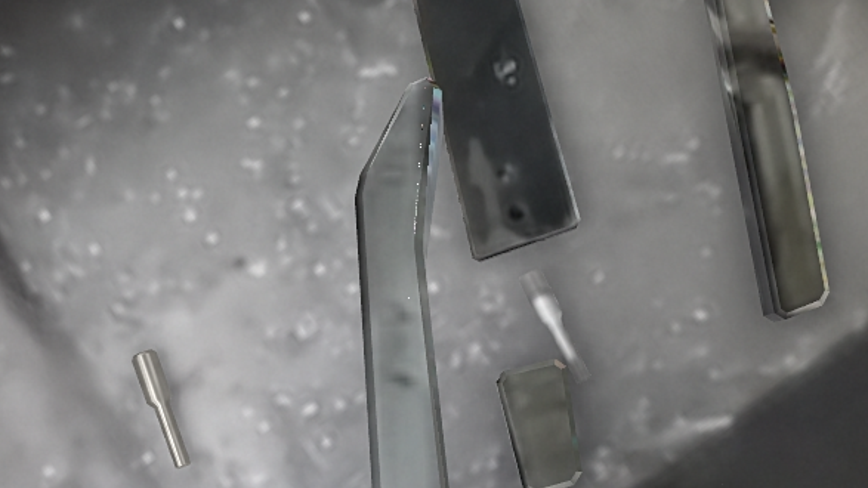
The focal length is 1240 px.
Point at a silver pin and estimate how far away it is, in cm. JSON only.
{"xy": [158, 398], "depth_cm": 29.4}
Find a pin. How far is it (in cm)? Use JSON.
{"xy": [534, 286], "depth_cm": 29.5}
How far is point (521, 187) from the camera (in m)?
0.298
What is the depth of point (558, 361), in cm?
28.9
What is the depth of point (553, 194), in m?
0.297
